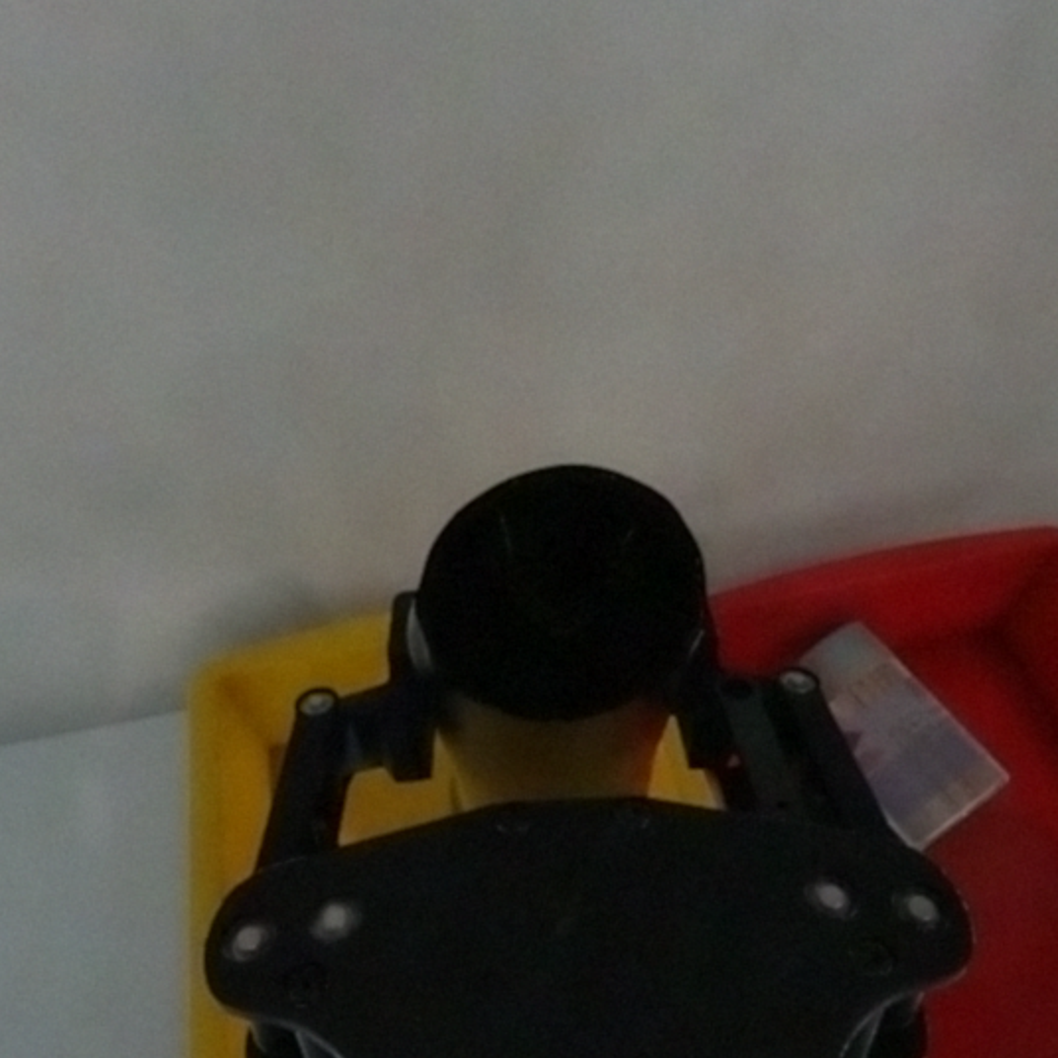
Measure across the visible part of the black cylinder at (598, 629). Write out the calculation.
Physical size ≈ 4.5 cm
Edges: (410, 650), (706, 618)
Apparent size = sqrt((706 - 410)^2 + (650 - 618)^2) = 298 px
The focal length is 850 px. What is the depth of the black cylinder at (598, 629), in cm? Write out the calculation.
Distance = focal length * physical size / apparent size = 850 * 4.5 / 298 = 12.8 cm
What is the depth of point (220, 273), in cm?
22.9
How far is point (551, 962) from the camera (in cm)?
9.8
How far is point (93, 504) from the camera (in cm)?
28.8
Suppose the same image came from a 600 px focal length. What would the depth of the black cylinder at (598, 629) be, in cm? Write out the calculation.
Distance = focal length * physical size / apparent size = 600 * 4.5 / 298 = 9.1 cm
